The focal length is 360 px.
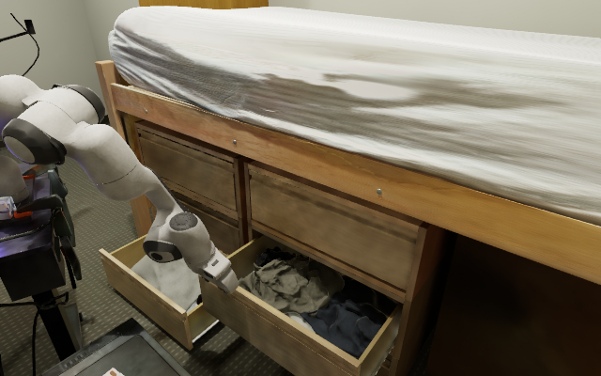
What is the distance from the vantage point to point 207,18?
1171 millimetres

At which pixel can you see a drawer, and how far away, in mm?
[163, 316], 1468 mm

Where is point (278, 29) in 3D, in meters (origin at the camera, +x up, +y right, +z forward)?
(0.428, -0.060, 0.986)

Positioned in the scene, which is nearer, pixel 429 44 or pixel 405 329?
pixel 429 44

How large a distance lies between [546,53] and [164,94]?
1.166m

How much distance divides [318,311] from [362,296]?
0.158 m

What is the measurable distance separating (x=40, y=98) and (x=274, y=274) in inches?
32.72

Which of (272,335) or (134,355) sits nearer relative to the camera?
(134,355)

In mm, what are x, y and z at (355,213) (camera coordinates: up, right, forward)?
(-74, 158, 1048)

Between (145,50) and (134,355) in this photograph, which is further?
(145,50)

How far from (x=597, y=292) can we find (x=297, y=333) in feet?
2.288

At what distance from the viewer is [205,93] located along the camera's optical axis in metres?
1.184

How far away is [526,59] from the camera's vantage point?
26.21 inches

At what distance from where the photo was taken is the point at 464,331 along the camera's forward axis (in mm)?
1140

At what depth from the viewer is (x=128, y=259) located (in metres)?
1.780

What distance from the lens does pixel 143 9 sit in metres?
1.314

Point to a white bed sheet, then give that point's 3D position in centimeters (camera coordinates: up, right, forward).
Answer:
(415, 84), at (21.1, 23.3, 74.0)

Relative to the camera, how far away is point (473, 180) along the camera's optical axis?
710 millimetres

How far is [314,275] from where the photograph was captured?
1276mm
